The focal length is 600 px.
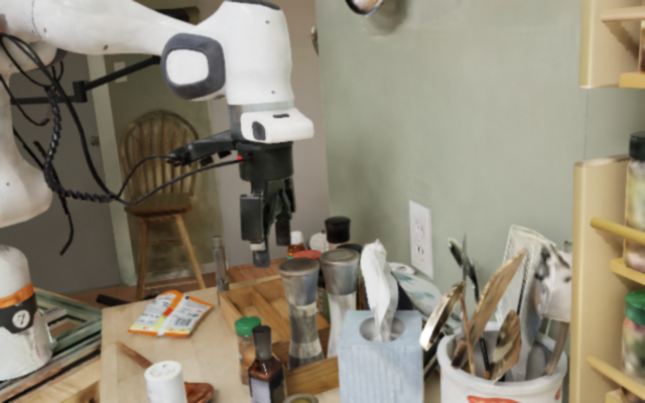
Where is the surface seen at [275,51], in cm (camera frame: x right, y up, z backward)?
(-5.9, 18.7, -75.2)

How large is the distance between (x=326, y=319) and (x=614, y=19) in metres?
0.749

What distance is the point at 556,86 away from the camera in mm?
637

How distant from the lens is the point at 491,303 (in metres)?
0.634

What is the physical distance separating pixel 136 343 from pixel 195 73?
1.979 ft

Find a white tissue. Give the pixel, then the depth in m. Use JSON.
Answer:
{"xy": [375, 267], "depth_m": 0.867}

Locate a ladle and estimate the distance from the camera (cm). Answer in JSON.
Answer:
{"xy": [443, 313], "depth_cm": 56.7}

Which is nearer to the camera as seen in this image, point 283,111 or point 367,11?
point 283,111

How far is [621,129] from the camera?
0.563 m

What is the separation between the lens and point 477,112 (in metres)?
0.786

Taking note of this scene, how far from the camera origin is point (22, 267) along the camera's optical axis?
1154mm

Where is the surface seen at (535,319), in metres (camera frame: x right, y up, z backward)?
(0.241, -0.134, -0.680)

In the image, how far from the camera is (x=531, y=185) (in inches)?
27.66

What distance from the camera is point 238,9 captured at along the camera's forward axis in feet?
2.426

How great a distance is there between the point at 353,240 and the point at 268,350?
523 millimetres

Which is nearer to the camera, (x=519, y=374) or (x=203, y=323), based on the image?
(x=519, y=374)

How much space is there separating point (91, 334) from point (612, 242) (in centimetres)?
118.5

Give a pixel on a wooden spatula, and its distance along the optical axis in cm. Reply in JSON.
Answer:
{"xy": [486, 307], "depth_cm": 62.5}

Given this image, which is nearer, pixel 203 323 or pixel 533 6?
pixel 533 6

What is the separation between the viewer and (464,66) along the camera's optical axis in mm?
800
